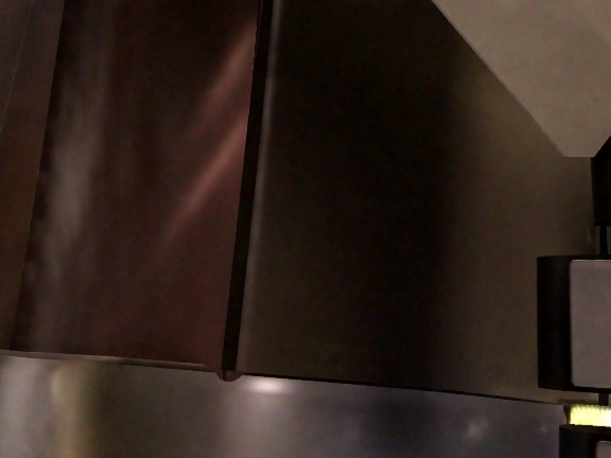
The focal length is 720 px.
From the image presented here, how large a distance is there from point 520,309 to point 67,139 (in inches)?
6.22

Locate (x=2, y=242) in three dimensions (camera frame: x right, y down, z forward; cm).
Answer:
(-10.6, 0.5, 25.4)

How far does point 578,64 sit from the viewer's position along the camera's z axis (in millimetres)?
142

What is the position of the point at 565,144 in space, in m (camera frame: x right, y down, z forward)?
(0.052, -0.017, 0.143)

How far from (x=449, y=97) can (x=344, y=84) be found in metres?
0.038

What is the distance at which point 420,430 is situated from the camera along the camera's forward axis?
0.582 feet

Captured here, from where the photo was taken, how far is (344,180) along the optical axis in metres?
0.173

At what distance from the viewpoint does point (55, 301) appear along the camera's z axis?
9.00 inches

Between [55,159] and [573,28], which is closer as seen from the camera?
[573,28]

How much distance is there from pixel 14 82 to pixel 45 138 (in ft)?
0.075

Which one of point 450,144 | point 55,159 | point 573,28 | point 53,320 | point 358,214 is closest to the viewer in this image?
point 573,28

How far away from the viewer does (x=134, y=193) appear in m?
0.202

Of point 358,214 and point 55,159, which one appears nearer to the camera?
point 358,214

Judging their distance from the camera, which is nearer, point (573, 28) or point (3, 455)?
point (573, 28)

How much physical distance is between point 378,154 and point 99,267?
0.089 metres

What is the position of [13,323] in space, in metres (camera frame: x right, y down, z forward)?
(-0.102, 0.033, 0.253)

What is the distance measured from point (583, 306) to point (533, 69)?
0.163ft

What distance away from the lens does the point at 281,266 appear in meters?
0.160

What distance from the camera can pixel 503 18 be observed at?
13.6cm

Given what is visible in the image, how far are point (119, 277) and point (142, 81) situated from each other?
0.057 meters

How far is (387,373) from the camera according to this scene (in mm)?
174

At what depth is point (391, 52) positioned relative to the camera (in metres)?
0.187

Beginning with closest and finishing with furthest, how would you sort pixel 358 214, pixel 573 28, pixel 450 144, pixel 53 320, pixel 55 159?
1. pixel 573 28
2. pixel 358 214
3. pixel 450 144
4. pixel 53 320
5. pixel 55 159
